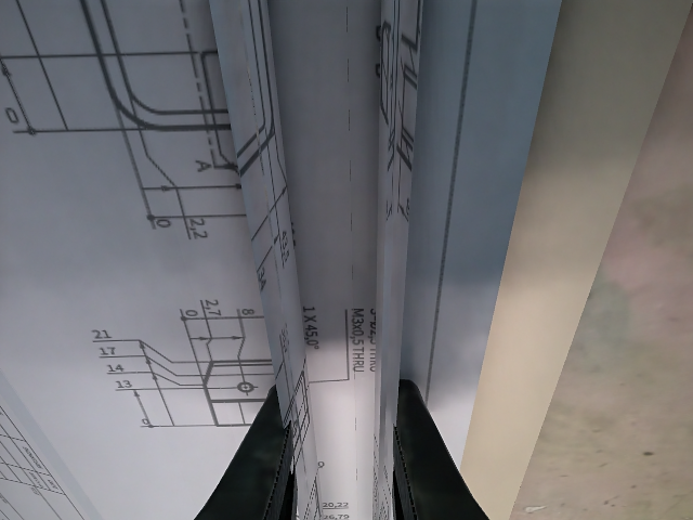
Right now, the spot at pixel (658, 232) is 7 cm from the gripper tips.
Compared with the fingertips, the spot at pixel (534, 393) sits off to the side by 5 cm right.
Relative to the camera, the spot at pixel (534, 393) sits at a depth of 13 cm.
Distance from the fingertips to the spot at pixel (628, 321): 7 cm.
